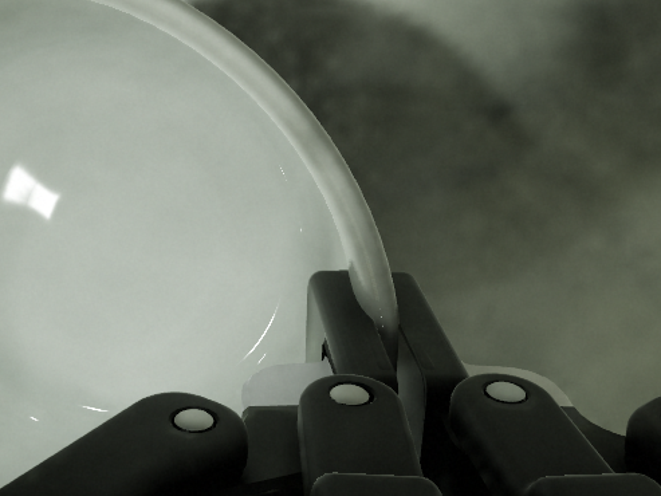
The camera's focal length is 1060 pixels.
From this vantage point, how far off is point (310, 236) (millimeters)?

192

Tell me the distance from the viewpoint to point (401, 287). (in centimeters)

16.1

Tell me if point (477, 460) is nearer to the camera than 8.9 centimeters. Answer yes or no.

no

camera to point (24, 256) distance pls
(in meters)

0.202

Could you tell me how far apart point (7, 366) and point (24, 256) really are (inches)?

1.0

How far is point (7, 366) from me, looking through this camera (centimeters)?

21.3

